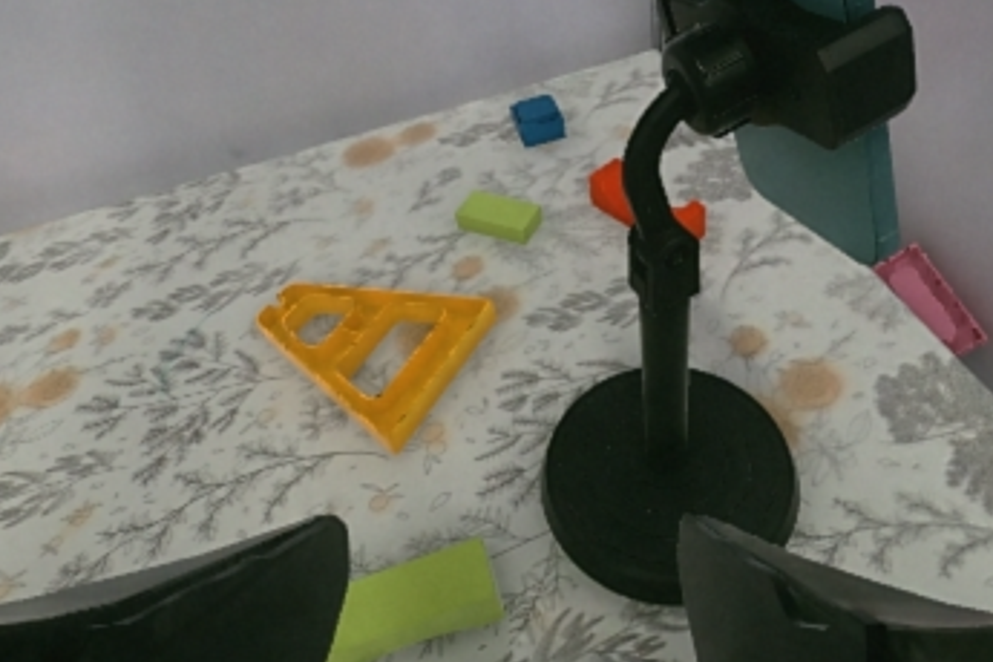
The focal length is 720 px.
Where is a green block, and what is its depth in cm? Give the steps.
Location: (456, 585)
Opposite edges: (388, 569), (415, 641)
Size in pixels = √((415 - 388)² + (641 - 569)²) = 77 px
Physical size ≈ 2.9 cm
Depth = focal length · physical size / size in pixels = 720 · 2.9 / 77 = 27.1 cm
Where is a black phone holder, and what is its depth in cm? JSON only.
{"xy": [640, 438], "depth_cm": 32.1}
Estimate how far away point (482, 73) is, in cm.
58.6
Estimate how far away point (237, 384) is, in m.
0.400
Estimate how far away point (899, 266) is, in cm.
40.9
